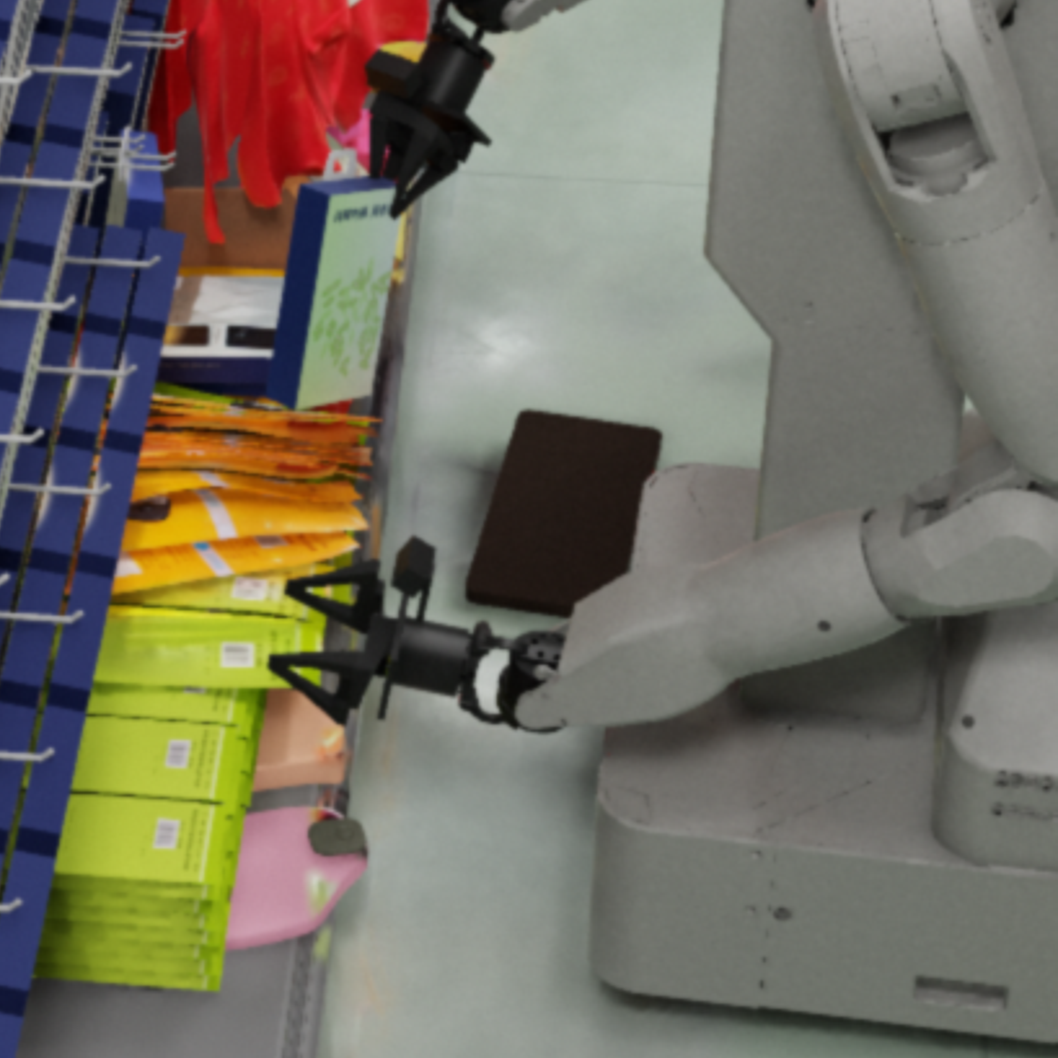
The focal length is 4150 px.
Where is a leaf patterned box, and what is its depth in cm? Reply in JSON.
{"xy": [340, 347], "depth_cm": 360.3}
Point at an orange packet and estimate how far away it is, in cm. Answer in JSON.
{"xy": [345, 487], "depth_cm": 371.0}
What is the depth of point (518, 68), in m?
4.83
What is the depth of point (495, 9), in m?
3.60
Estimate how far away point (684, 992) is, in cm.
351.1
